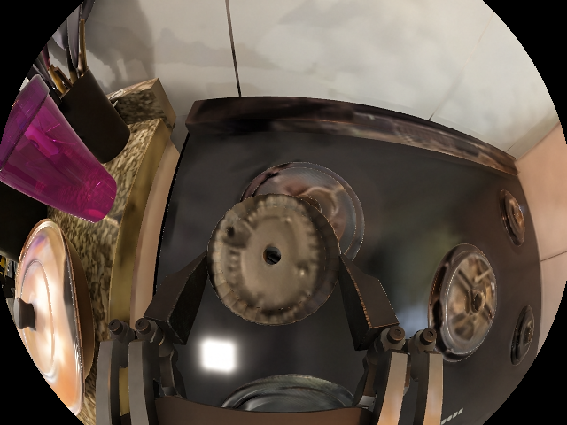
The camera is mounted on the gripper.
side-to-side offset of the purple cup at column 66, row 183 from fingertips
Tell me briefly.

Maybe 205 mm to the left.

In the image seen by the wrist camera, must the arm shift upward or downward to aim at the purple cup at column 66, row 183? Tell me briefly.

Up, in the camera frame.

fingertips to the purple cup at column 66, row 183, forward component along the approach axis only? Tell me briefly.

Around 14 mm forward.

